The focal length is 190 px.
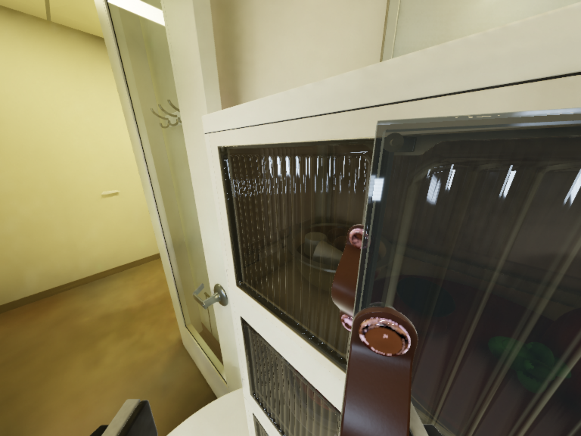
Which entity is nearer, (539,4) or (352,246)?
(352,246)

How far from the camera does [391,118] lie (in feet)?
0.331

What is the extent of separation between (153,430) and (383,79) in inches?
7.19

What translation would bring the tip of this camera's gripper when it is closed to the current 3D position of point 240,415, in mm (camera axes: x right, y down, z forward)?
(-146, 546, 505)

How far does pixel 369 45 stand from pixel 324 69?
0.102 m

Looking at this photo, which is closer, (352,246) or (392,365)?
(392,365)

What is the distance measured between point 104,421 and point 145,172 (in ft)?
4.914

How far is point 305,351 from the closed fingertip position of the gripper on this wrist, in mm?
154

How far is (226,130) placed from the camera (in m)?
0.207

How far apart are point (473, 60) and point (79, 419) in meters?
2.130

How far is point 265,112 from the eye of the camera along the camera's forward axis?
0.529 ft

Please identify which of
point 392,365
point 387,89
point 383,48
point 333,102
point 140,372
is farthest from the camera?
point 140,372

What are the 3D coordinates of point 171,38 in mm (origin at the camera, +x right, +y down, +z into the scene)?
(-320, -481, 508)

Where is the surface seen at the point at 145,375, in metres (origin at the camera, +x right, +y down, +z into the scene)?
(-1.039, 1.131, 1.355)

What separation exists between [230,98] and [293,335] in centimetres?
75.7

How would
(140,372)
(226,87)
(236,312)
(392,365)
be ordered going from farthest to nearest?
(140,372), (226,87), (236,312), (392,365)

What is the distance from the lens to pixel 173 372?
4.504ft

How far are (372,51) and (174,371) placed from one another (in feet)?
6.673

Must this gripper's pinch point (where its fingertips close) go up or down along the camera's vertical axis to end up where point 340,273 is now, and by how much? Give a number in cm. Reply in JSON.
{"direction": "up", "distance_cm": 3.1}

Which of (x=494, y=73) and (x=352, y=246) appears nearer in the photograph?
(x=494, y=73)

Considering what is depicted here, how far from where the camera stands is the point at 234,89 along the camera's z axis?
0.652 meters

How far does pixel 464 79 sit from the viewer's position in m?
0.080

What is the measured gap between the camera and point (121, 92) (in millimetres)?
941

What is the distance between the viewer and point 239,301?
30.2 cm

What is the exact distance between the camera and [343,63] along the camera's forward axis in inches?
15.96

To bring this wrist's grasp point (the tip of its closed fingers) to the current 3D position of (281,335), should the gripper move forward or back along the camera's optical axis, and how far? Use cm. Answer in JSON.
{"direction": "forward", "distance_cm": 15.6}

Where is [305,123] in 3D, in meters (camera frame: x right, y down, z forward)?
(0.011, -0.069, 0.137)
